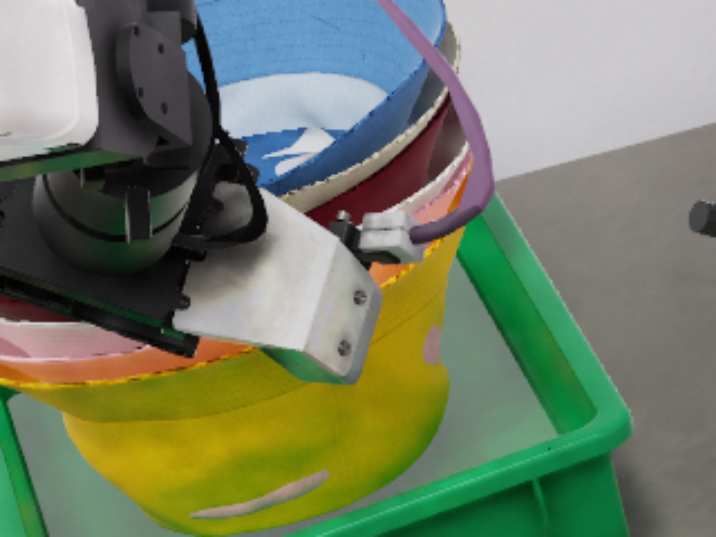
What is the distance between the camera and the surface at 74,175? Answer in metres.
~1.72 m
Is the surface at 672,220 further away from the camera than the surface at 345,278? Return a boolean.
true
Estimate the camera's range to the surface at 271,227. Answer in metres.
~1.83 m
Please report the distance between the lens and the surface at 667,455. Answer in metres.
~1.98 m
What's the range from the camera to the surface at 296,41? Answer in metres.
~2.07 m
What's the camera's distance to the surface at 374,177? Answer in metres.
~1.91 m
